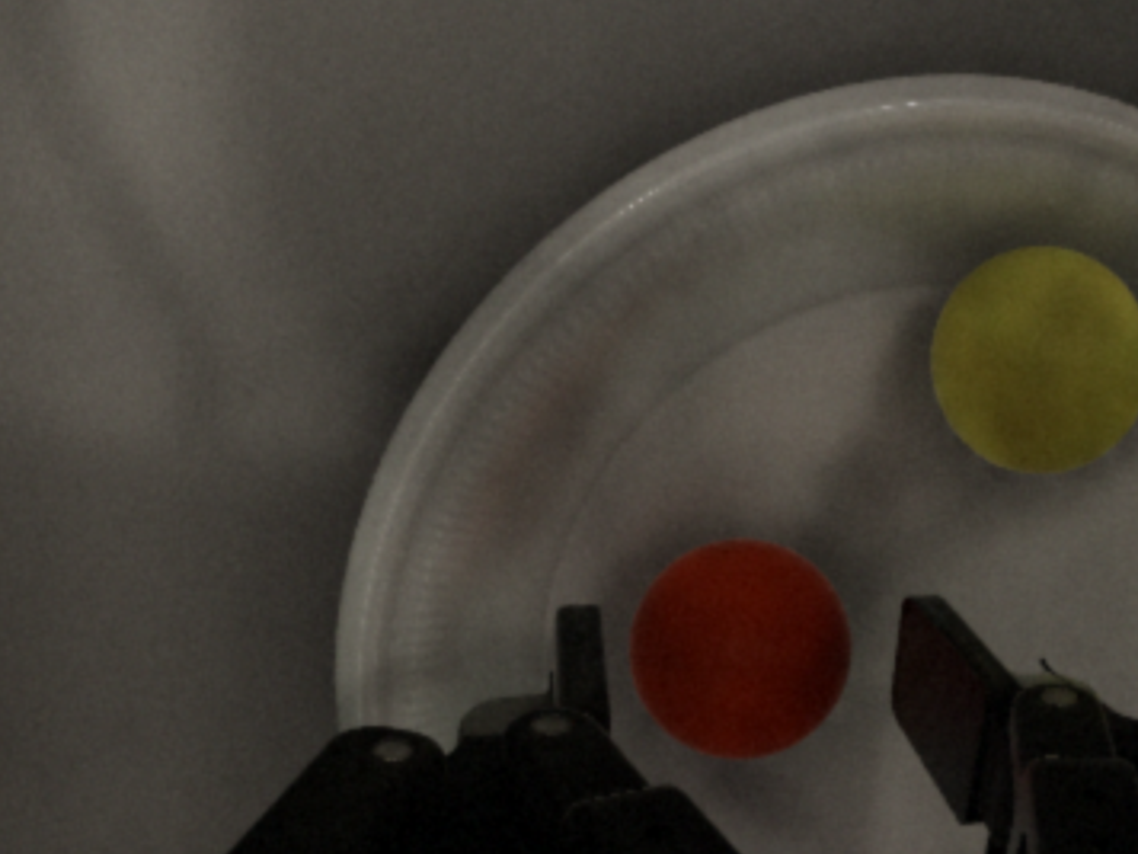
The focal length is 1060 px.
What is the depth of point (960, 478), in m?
0.199
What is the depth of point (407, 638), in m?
0.178
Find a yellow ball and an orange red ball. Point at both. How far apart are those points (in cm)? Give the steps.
Yellow ball: at (1043, 337), depth ~ 15.7 cm
Orange red ball: at (730, 657), depth ~ 16.3 cm
Offset across the image ~ 7.1 cm
Depth offset = 16.3 - 15.7 = 0.6 cm
Total distance = sqrt(offset across the image**2 + depth offset**2) = sqrt(7.1**2 + 0.6**2) = 7.1 cm
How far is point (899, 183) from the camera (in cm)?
17.1
